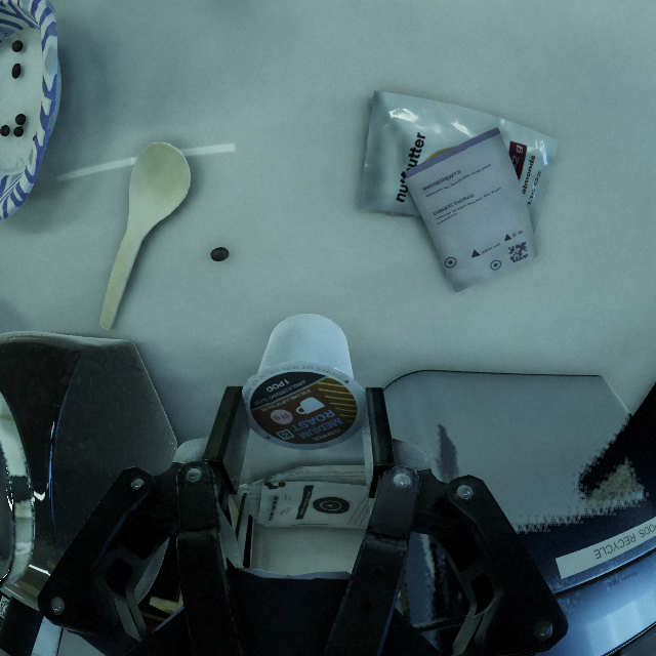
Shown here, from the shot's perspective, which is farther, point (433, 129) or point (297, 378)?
point (433, 129)

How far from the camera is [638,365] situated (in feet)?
0.785

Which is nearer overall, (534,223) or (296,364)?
(296,364)

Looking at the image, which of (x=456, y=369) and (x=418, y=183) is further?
(x=456, y=369)

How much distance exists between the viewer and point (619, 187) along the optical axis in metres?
0.151

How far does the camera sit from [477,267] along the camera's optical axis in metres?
0.185

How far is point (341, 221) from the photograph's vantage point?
6.98 inches

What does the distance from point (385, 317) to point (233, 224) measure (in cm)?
10.8

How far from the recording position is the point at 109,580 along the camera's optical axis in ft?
0.229

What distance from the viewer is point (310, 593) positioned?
6.4 cm

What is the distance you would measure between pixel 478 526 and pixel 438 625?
84mm

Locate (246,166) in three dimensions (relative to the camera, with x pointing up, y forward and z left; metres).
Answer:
(0.084, 0.160, 0.042)

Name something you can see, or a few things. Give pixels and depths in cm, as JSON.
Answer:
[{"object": "cream utensil", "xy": [150, 176], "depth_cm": 15.7}, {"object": "coffee pod", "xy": [323, 394], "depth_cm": 12.3}, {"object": "packets", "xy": [400, 148], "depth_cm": 14.7}]

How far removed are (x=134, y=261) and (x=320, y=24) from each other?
174 millimetres

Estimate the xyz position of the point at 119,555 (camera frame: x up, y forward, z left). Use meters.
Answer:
(-0.066, 0.070, 0.061)

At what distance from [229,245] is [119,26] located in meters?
0.151

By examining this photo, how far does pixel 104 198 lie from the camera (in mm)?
164

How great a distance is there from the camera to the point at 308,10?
112 millimetres
